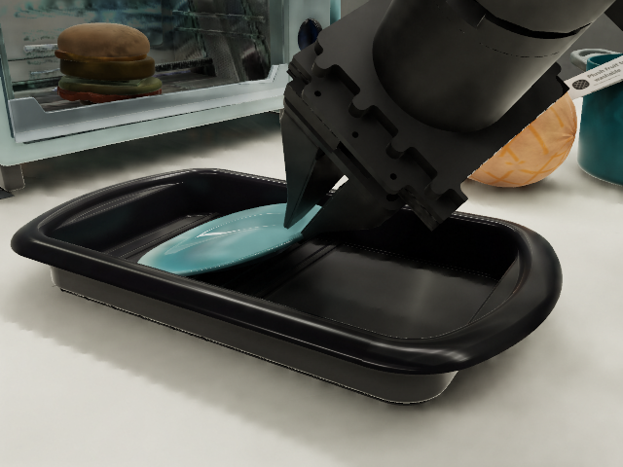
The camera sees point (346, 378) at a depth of 9.2 inches.
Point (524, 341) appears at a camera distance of 10.7 inches.
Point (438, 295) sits 12.1 inches from the camera.
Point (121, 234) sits 14.3 inches from the camera.
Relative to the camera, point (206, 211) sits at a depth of 16.2 inches.
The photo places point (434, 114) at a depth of 8.7 inches.
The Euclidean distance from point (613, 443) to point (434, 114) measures 5.0 inches.
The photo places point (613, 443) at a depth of 8.4 inches.
